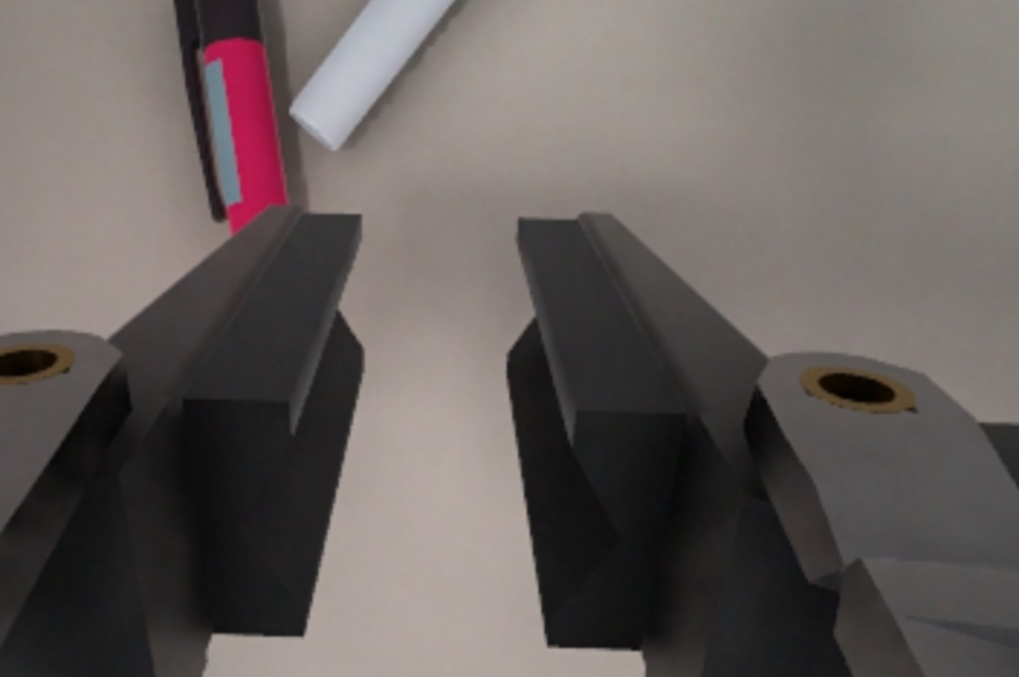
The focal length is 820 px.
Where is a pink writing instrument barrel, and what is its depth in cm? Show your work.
Position in the image: (259, 180)
Edge pixels: (188, 100), (271, 88)
Span in the image = √((271 - 188)² + (100 - 88)²) = 84 px
Real span ≈ 1.5 cm
Distance = focal length · real span / span in the image = 820 · 1.5 / 84 = 14.6 cm
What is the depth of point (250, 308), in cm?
7.2
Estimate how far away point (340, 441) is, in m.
0.089
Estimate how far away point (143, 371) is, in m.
0.058
